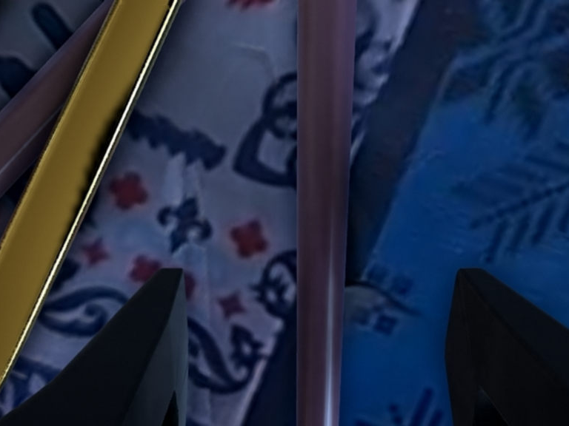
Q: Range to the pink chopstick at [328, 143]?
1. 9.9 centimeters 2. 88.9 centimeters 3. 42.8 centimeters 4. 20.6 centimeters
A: 1.
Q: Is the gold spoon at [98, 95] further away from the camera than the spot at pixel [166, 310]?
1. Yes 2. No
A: 1.
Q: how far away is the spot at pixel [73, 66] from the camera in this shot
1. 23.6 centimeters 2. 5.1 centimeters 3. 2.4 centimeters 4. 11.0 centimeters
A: 4.
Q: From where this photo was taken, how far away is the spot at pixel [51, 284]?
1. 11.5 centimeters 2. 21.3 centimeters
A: 1.
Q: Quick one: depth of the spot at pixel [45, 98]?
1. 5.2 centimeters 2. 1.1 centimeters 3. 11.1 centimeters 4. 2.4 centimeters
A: 3.
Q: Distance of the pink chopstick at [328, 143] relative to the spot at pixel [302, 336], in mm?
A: 24 millimeters.
